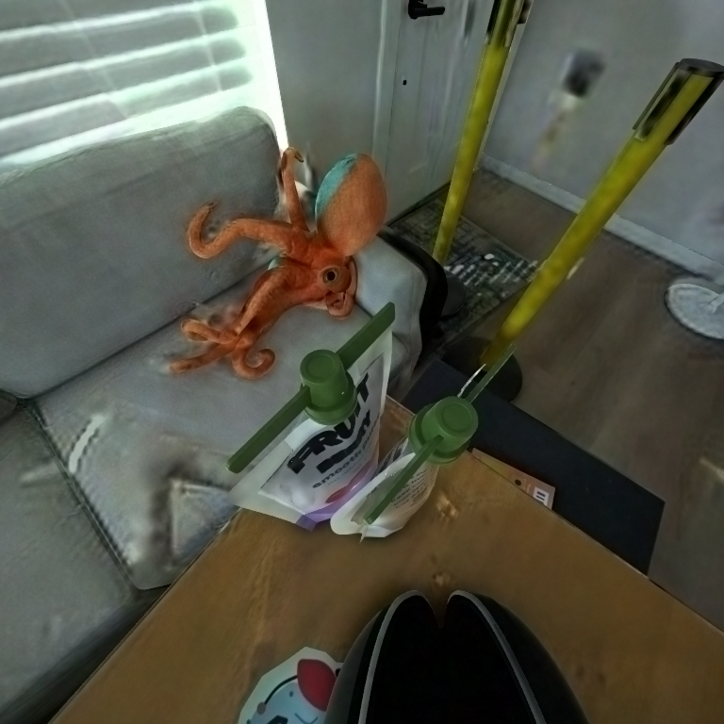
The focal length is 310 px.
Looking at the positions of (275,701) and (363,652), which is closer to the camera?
(363,652)

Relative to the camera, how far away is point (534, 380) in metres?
1.309

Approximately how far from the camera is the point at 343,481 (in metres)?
0.143

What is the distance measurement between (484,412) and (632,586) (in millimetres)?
645

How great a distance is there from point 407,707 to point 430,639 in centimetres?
2.7

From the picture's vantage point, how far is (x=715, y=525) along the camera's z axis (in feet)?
3.431

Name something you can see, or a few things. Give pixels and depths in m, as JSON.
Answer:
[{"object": "barrier post", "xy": [685, 93], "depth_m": 0.510}]

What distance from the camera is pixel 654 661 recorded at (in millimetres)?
153

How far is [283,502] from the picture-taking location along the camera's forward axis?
0.124m

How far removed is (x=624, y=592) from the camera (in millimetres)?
167

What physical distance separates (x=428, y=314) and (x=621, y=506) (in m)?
0.791

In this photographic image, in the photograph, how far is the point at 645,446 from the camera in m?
1.179

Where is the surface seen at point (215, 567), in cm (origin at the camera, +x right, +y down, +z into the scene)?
(-8.0, 11.2, 16.7)

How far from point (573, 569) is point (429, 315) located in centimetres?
107.9

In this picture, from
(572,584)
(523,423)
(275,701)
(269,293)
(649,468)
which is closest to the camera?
(275,701)

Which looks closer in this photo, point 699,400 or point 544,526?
point 544,526

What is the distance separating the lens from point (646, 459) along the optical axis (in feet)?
3.782

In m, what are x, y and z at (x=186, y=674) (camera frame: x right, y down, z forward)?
(-0.083, 0.148, 0.145)
